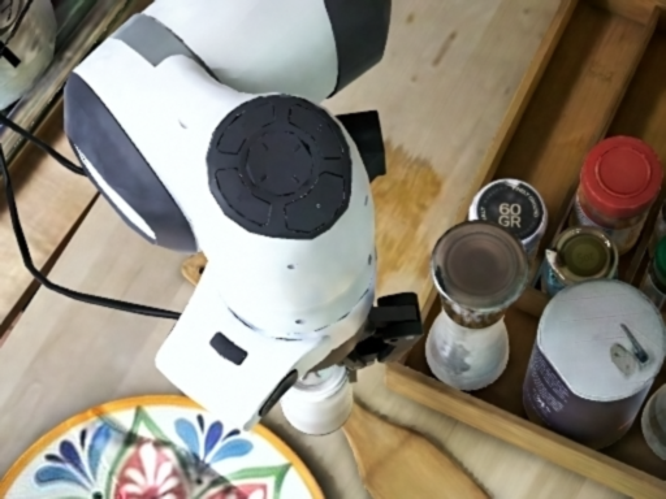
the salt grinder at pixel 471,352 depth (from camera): 1.33 m
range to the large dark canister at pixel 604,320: 1.26 m
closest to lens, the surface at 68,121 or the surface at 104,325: the surface at 68,121
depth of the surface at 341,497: 1.37 m
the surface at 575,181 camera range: 1.41 m
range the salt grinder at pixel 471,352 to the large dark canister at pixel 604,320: 0.11 m
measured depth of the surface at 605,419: 1.29 m
